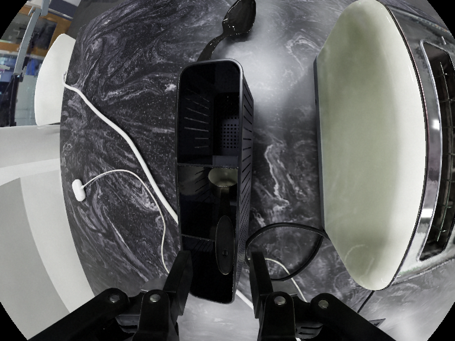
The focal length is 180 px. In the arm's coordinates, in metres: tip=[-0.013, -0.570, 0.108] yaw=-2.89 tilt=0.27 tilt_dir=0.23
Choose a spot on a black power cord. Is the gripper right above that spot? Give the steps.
Black power cord: at (291, 224)
Going straight down, the gripper lands at: (237, 227)
Offset right in the picture ~ 0.057 m
Offset up in the picture ~ -0.035 m
Picture right, in the arm's axes = (cos(yaw), sin(yaw)) = (cos(-2.89), sin(-2.89)) = (-0.969, -0.249)
Picture up, in the arm's axes = (-sin(yaw), cos(yaw)) = (0.249, -0.969)
Move = offset right * picture right + offset up * picture up = 0.057 * (-0.969, -0.249) + (-0.035) * (0.249, -0.969) = (-0.064, 0.020) m
Target = tip + move = (-0.013, -0.570) + (-0.064, 0.020) = (-0.077, -0.550) m
Length of the move = sqrt((-0.064)**2 + 0.020**2) = 0.067 m
Lined up (within 0.02 m)? 0.067 >= 0.02, so no
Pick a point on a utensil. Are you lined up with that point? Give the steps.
Utensil: at (227, 189)
Going straight down, the gripper lands at: (237, 227)
Offset right in the picture ~ -0.025 m
Offset up in the picture ~ 0.020 m
Picture right, in the arm's axes = (cos(yaw), sin(yaw)) = (cos(-2.89), sin(-2.89)) = (-0.969, -0.249)
Picture up, in the arm's axes = (-sin(yaw), cos(yaw)) = (0.249, -0.969)
Move = offset right * picture right + offset up * picture up = -0.025 * (-0.969, -0.249) + 0.020 * (0.249, -0.969) = (0.029, -0.013) m
Target = tip + move = (-0.013, -0.570) + (0.029, -0.013) = (0.016, -0.583) m
Length of the move = sqrt(0.029**2 + (-0.013)**2) = 0.032 m
Lined up (within 0.02 m)? 0.032 >= 0.02, so no
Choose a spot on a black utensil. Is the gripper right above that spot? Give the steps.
Black utensil: at (241, 10)
Going straight down, the gripper lands at: (237, 227)
Offset right in the picture ~ -0.012 m (measured parallel to the ground, though from here the point appears right of the landing spot)
Offset up in the picture ~ 0.287 m
Picture right, in the arm's axes = (cos(yaw), sin(yaw)) = (cos(-2.89), sin(-2.89)) = (-0.969, -0.249)
Picture up, in the arm's axes = (-sin(yaw), cos(yaw)) = (0.249, -0.969)
Move = offset right * picture right + offset up * picture up = -0.012 * (-0.969, -0.249) + 0.287 * (0.249, -0.969) = (0.083, -0.275) m
Target = tip + move = (-0.013, -0.570) + (0.083, -0.275) = (0.070, -0.845) m
Length of the move = sqrt(0.083**2 + (-0.275)**2) = 0.287 m
Lined up (within 0.02 m)? 0.287 >= 0.02, so no
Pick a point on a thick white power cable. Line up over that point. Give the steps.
Thick white power cable: at (169, 210)
Going straight down, the gripper lands at: (237, 227)
Offset right in the picture ~ -0.140 m
Offset up in the picture ~ -0.039 m (measured parallel to the ground, though from here the point appears above the landing spot)
Picture right, in the arm's axes = (cos(yaw), sin(yaw)) = (cos(-2.89), sin(-2.89)) = (-0.969, -0.249)
Picture up, in the arm's axes = (-sin(yaw), cos(yaw)) = (0.249, -0.969)
Move = offset right * picture right + offset up * picture up = -0.140 * (-0.969, -0.249) + (-0.039) * (0.249, -0.969) = (0.126, 0.073) m
Target = tip + move = (-0.013, -0.570) + (0.126, 0.073) = (0.113, -0.497) m
Length of the move = sqrt(0.126**2 + 0.073**2) = 0.146 m
Lined up before moving (within 0.02 m)? 0.146 >= 0.02, so no
